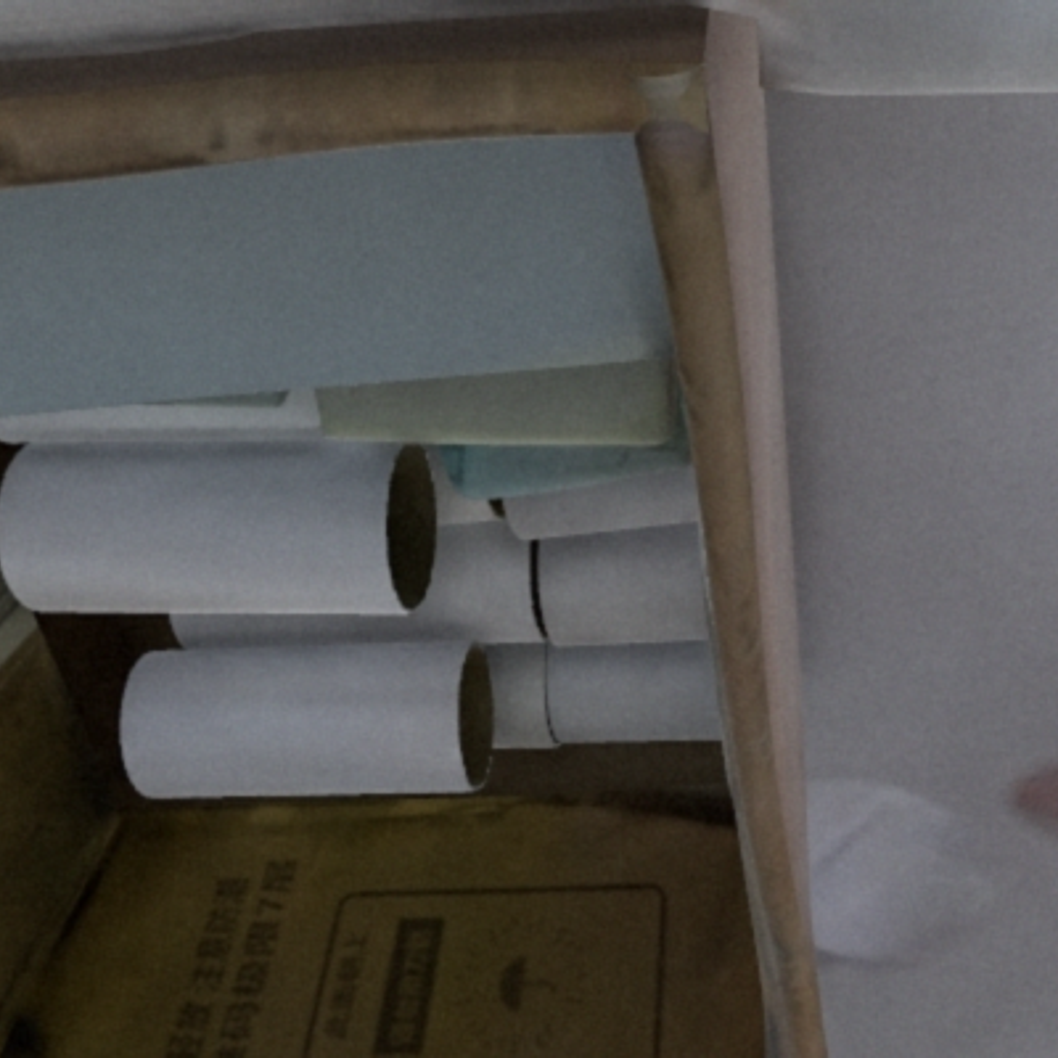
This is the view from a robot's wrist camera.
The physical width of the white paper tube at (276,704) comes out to 4.4cm.
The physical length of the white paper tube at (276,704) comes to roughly 10.9cm.
